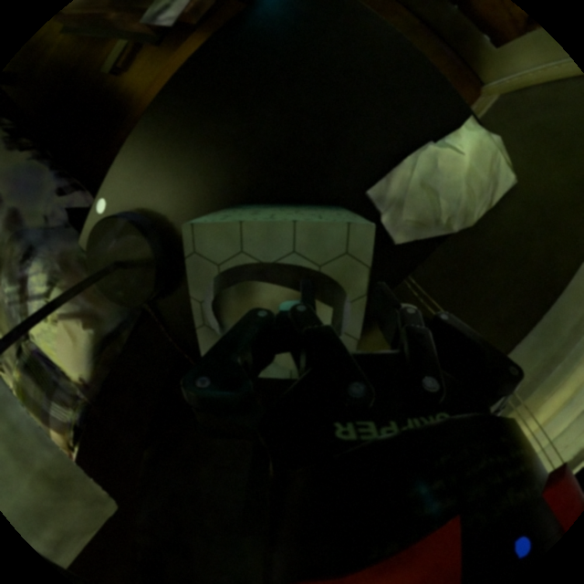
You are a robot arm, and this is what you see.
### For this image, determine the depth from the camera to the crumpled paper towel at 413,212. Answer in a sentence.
The range from the camera to the crumpled paper towel at 413,212 is 23.5cm.

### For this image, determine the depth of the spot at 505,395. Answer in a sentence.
The spot at 505,395 sits 7.2cm from the camera.

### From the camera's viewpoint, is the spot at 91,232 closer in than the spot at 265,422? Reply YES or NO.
NO

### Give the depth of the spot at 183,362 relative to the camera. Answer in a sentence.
The scene depth at the spot at 183,362 is 120.4cm.

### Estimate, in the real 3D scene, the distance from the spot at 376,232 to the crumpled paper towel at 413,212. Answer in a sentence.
A straight line from the spot at 376,232 to the crumpled paper towel at 413,212 would be 4.7cm long.

